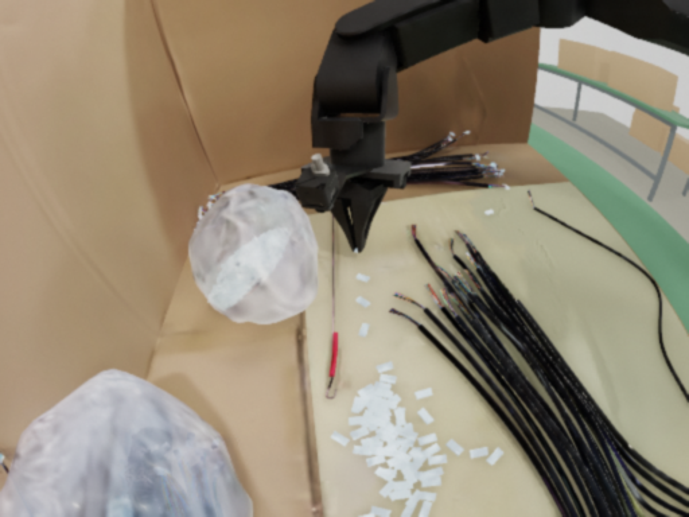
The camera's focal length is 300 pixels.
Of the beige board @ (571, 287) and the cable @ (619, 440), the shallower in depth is the cable.
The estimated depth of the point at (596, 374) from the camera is 19.7 cm.
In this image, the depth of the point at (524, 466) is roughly 16.1 cm.
